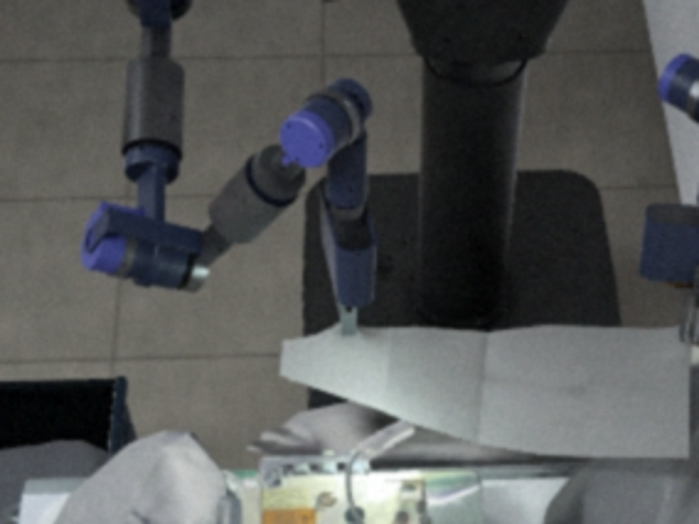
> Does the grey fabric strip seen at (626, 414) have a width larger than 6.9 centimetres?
yes
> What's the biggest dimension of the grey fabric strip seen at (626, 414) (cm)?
approx. 50 centimetres
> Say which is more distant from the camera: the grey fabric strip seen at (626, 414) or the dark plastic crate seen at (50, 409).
the dark plastic crate
